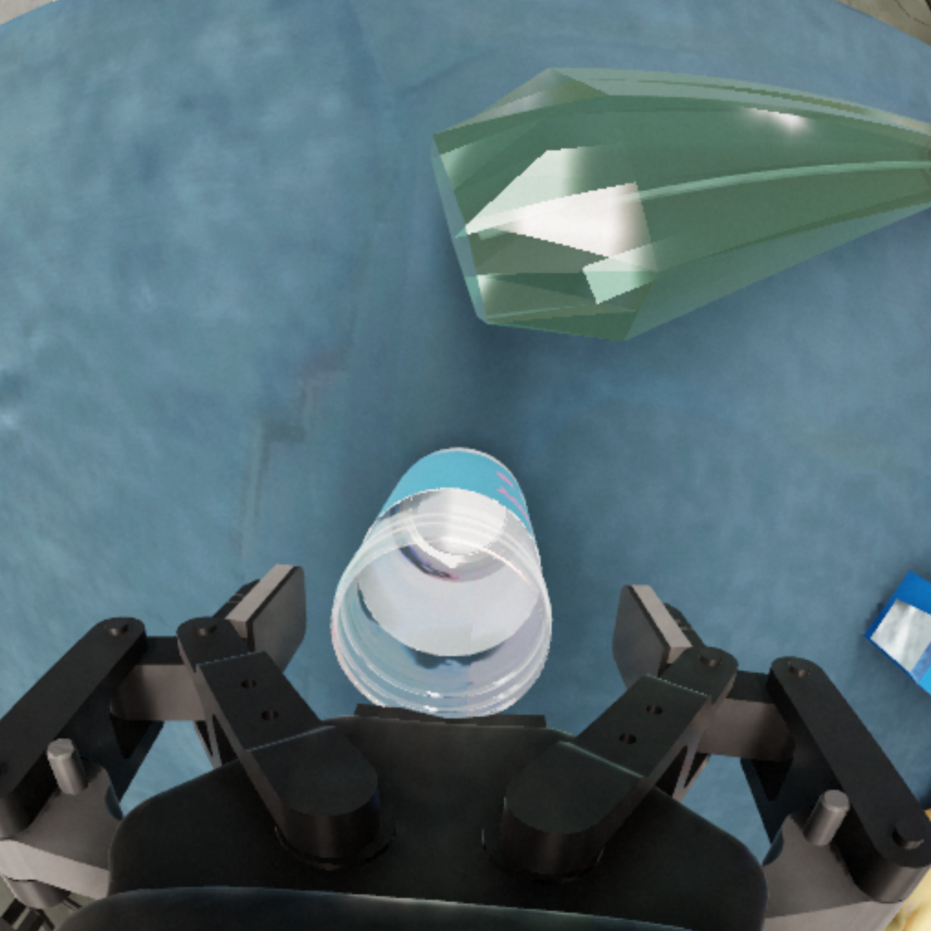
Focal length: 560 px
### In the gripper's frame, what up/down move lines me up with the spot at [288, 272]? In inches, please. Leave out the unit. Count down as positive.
-4.1

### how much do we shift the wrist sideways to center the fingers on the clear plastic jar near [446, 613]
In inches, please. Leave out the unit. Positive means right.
-0.3

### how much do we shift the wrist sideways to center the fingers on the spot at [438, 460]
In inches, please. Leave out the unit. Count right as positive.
-0.4

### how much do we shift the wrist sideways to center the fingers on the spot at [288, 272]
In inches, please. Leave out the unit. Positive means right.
-2.9

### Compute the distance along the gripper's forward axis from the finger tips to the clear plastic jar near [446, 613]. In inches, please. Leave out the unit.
1.6

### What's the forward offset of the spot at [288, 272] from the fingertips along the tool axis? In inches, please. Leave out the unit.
3.2

